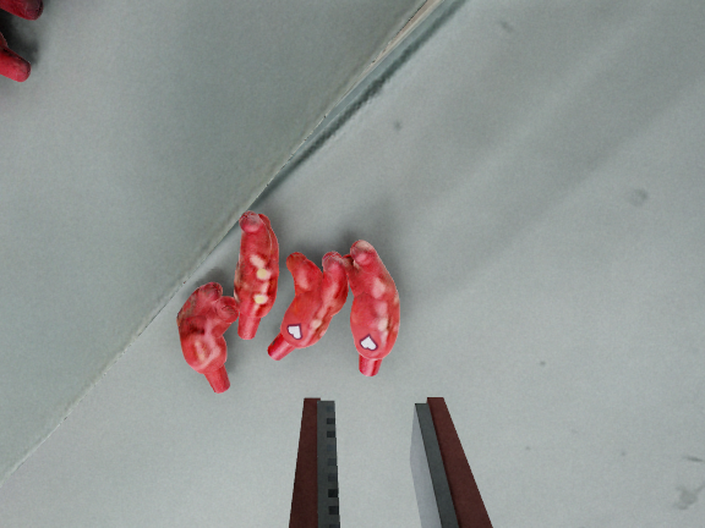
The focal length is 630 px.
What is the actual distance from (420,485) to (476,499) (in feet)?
0.07

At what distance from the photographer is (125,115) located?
0.541 feet

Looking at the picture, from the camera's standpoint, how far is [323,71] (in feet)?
0.47

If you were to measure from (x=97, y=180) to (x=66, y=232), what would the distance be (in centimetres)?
2.1

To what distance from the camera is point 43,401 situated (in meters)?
0.20

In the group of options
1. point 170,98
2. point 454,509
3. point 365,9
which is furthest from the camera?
point 170,98

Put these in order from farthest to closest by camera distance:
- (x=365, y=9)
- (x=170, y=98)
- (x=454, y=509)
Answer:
(x=170, y=98)
(x=365, y=9)
(x=454, y=509)

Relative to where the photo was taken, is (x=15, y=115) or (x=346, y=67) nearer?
(x=346, y=67)

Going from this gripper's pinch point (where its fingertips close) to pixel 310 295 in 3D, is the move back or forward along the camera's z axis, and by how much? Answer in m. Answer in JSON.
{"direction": "forward", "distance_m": 0.037}

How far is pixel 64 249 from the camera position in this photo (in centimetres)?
18.3

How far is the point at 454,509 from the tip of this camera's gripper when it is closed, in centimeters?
3.5

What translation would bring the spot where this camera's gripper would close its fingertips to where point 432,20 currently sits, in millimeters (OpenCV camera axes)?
(15, -99, 7)

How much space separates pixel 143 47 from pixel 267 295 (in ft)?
0.25

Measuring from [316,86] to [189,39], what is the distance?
0.118 feet

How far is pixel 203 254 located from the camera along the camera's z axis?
167 mm

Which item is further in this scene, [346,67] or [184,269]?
[184,269]

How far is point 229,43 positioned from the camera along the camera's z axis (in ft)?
0.49

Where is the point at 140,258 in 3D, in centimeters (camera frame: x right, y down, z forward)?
(-6.0, -0.2, 17.4)

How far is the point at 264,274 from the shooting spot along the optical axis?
0.18 meters

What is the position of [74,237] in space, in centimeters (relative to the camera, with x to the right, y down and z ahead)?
(-8.2, -0.8, 18.1)

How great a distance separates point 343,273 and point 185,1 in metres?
0.08

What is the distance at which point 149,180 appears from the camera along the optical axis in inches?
6.58

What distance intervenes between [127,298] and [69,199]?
0.110 feet

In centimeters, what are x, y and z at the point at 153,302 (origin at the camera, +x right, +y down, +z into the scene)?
(-5.7, 1.1, 17.6)

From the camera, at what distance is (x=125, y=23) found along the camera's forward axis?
0.16 meters

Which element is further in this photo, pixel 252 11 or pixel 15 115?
pixel 15 115
